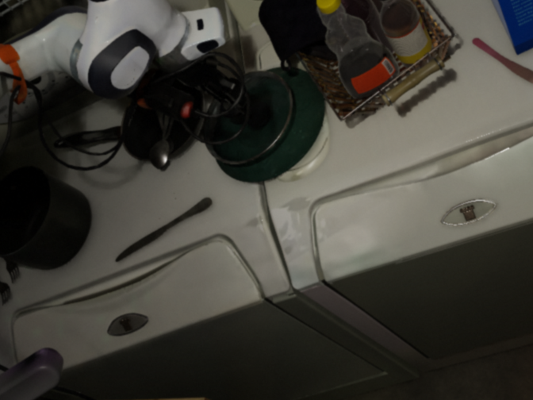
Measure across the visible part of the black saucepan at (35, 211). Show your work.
True span ≈ 20.3 cm
Edges: (34, 166), (37, 268)
Span in the image = √((37 - 34)² + (268 - 166)²) = 102 px
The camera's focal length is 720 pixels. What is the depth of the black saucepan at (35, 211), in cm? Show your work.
Distance = focal length · true span / span in the image = 720 · 20.3 / 102 = 143.3 cm
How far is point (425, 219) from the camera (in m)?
1.221
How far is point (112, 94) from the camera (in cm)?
102.9
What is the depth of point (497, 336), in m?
1.752
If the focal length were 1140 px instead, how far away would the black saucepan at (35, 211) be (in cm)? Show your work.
Distance = focal length · true span / span in the image = 1140 · 20.3 / 102 = 226.9 cm
